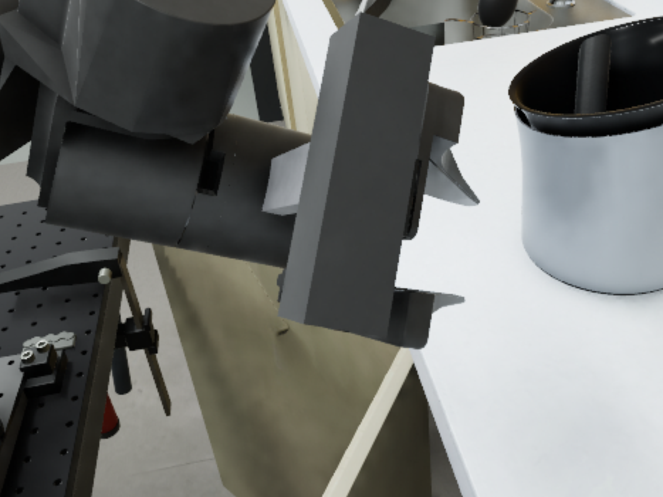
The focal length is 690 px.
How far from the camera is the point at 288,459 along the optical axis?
3.438 feet

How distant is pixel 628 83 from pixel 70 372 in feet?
1.87

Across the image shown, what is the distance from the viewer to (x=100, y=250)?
752 millimetres

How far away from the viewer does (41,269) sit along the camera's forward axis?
0.74m

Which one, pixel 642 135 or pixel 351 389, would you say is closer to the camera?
pixel 642 135

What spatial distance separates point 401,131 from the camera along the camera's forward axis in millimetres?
200

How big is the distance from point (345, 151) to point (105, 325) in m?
0.62

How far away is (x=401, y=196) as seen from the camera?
0.20m

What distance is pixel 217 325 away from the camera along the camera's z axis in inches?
38.97

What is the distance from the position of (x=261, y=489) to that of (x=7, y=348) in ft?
2.00

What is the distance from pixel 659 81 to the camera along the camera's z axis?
22.29 inches

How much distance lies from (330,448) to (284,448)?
0.13 metres

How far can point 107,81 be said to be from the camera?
8.01 inches

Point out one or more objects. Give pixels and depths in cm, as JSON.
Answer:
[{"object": "grey bin", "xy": [595, 237], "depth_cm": 52.6}]

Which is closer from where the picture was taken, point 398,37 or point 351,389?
point 398,37

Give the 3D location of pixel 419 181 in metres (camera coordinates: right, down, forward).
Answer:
(0.033, -0.025, 0.254)

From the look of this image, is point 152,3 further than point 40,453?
No

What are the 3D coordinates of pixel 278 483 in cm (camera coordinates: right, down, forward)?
(-8.1, 36.6, 112.6)
